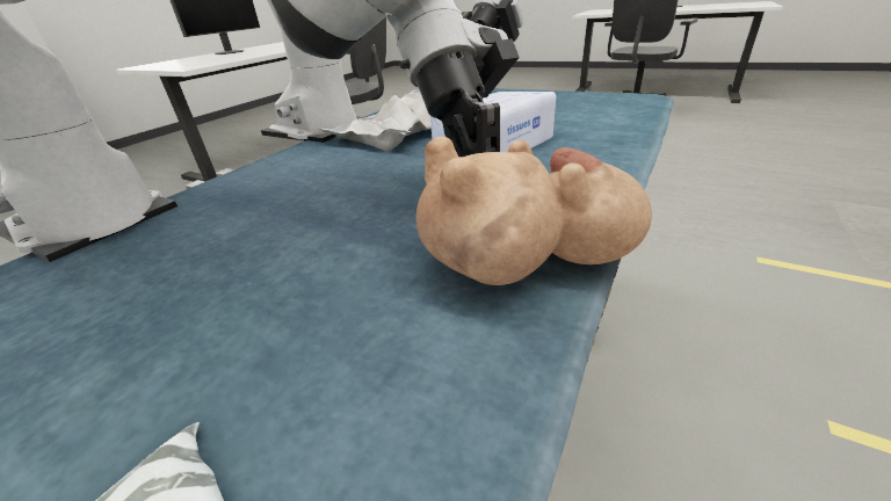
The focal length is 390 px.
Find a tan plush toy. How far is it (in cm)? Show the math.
Pixel: (573, 210)
Edge pixels: (416, 208), (651, 219)
Size in pixels = √((651 − 416)² + (219 − 208)²) = 235 px
Physical size ≈ 22.3 cm
Distance = focal length × physical size ÷ size in pixels = 390 × 22.3 ÷ 235 = 37.0 cm
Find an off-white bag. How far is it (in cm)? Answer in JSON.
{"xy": [381, 130], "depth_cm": 77.5}
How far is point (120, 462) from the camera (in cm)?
27.4
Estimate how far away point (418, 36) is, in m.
0.45
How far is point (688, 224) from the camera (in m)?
1.88
